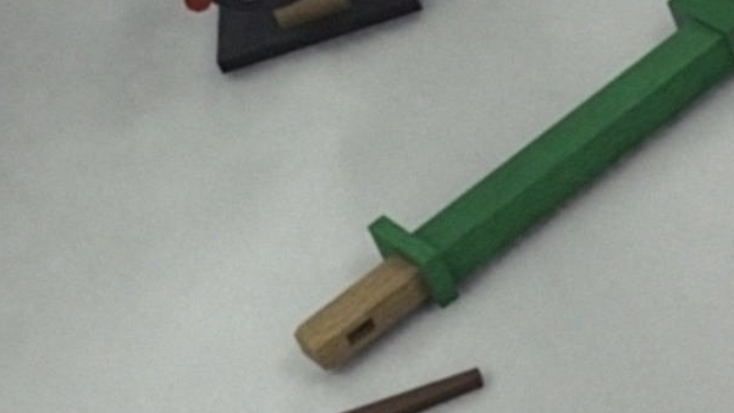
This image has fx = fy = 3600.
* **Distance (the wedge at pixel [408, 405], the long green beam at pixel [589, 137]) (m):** 0.19
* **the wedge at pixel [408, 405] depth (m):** 1.88
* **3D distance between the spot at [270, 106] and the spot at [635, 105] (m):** 0.27
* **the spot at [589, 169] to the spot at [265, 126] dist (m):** 0.25
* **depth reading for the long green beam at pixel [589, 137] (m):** 1.96
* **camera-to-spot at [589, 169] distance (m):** 1.96
